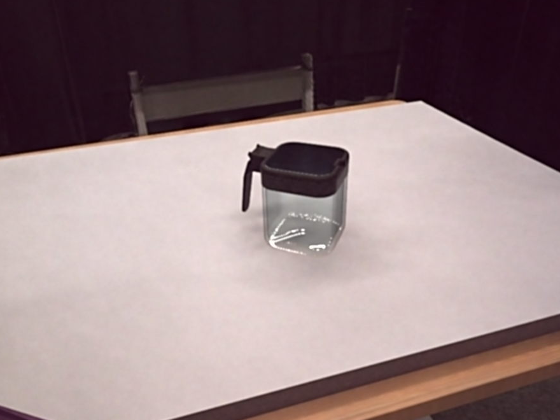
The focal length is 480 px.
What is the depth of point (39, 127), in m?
2.179
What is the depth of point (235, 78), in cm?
218.9
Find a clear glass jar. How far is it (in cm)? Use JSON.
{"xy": [315, 222], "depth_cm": 45.0}
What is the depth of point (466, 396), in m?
0.359
